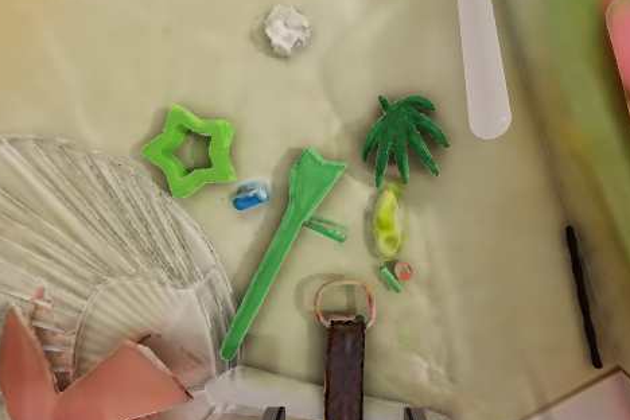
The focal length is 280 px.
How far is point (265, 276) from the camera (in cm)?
14.8
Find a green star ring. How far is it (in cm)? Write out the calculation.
Location: (220, 163)
Endpoints: (177, 197), (202, 119)
Size in pixels = sqrt((202 - 177)^2 + (197 - 119)^2) = 82 px
Actual size ≈ 4.2 cm
Depth = focal length * actual size / size in pixels = 280 * 4.2 / 82 = 14.3 cm
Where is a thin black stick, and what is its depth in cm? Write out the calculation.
Location: (572, 252)
Endpoints: (568, 225), (597, 368)
Size in pixels = sqrt((597 - 568)^2 + (368 - 225)^2) = 146 px
Actual size ≈ 8.1 cm
Depth = focal length * actual size / size in pixels = 280 * 8.1 / 146 = 15.5 cm
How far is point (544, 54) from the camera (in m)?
0.14
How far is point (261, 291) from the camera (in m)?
0.15
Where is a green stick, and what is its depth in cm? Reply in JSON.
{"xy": [310, 194], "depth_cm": 14.7}
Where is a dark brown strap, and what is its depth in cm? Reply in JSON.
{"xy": [345, 346], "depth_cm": 15.1}
